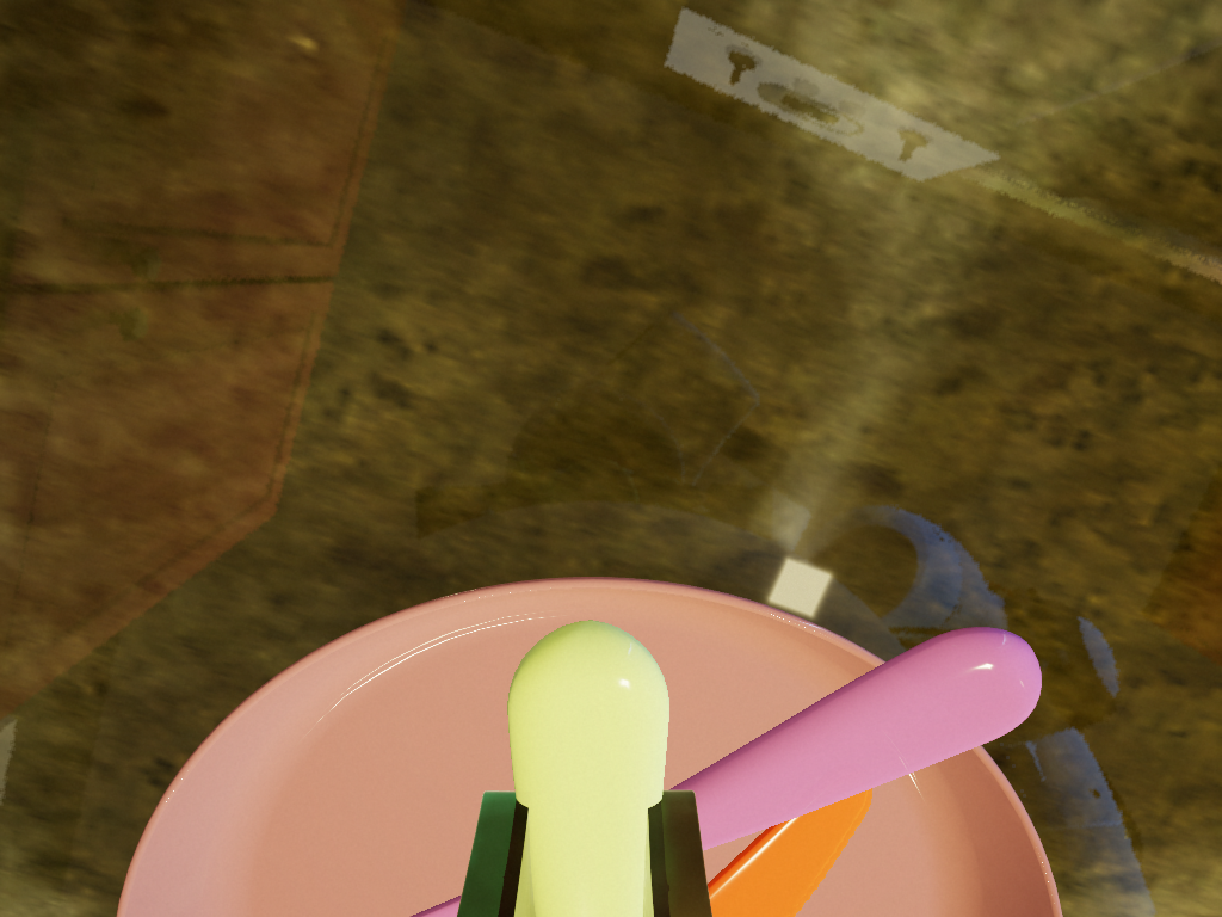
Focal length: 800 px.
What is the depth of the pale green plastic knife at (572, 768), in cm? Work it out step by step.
Actual span ≈ 2.2 cm
Edges: (512, 768), (664, 768)
Span in pixels = 664 - 512 = 152 px
Depth = focal length * actual span / span in pixels = 800 * 2.2 / 152 = 11.6 cm
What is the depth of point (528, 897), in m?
0.114
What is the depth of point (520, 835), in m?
0.110
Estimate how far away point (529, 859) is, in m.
0.116
